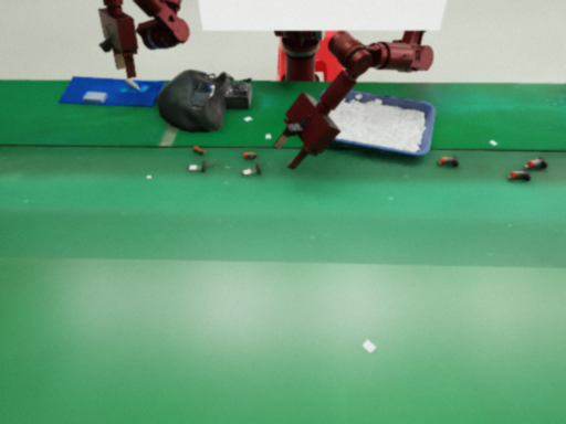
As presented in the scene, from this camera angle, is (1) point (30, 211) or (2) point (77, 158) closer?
(1) point (30, 211)

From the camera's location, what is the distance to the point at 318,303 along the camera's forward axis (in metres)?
0.940

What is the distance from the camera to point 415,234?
106.8 cm

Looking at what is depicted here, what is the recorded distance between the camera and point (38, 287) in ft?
3.206

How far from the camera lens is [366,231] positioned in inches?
42.43

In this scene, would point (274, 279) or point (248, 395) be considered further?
point (274, 279)

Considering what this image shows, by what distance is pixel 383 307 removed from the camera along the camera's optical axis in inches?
36.62

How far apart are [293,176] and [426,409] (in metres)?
0.643

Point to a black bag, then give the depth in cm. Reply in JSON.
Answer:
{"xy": [190, 118], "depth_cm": 133.5}

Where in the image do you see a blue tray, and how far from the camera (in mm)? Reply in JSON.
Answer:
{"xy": [426, 109], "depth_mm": 1370}

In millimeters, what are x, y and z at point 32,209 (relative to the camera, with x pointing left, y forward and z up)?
(620, 1146, 7)

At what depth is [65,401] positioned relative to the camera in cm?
81.5

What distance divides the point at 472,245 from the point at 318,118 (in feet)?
1.493

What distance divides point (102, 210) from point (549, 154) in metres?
1.189

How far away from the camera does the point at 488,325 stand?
2.951ft

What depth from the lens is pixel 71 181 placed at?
1.215 m

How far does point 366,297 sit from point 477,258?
0.900ft

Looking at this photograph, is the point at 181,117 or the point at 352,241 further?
the point at 181,117

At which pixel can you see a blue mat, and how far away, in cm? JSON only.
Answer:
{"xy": [144, 97], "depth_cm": 147.1}

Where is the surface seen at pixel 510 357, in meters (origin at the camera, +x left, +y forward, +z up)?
(-0.419, 0.855, -0.268)
